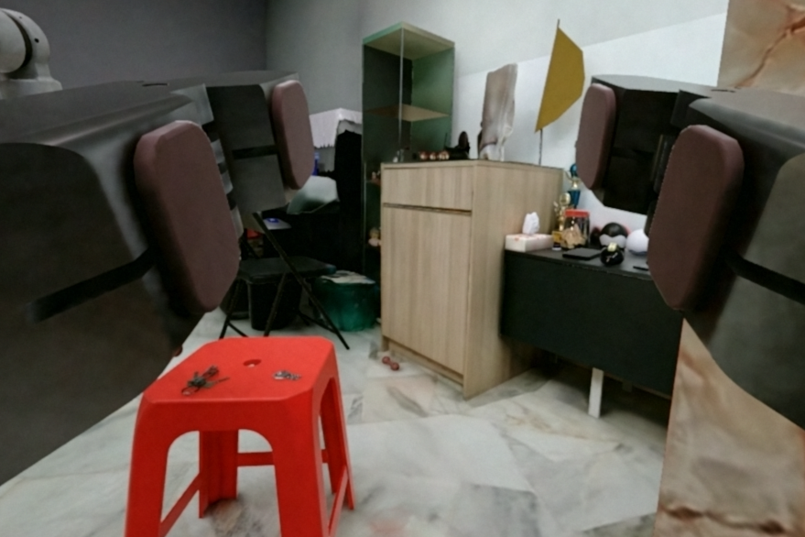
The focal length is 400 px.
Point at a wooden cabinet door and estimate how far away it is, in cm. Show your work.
Pixel: (436, 325)
Opposite edges: (420, 352), (426, 209)
Size in the image = sqrt((426 - 420)^2 + (352 - 209)^2) = 143 px
Actual size ≈ 61.6 cm
Distance = focal length * actual size / size in the image = 400 * 61.6 / 143 = 172.3 cm
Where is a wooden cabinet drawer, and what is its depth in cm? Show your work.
Pixel: (431, 190)
Opposite edges: (426, 206), (428, 167)
Size in the image = sqrt((428 - 426)^2 + (206 - 167)^2) = 39 px
Actual size ≈ 15.3 cm
Distance = focal length * actual size / size in the image = 400 * 15.3 / 39 = 156.9 cm
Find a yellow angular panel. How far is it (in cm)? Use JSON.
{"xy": [567, 85], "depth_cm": 166.7}
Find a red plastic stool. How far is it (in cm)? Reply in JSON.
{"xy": [255, 410], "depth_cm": 65.4}
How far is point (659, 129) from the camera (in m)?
0.102
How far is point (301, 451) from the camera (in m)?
0.670
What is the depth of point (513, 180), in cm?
155.3
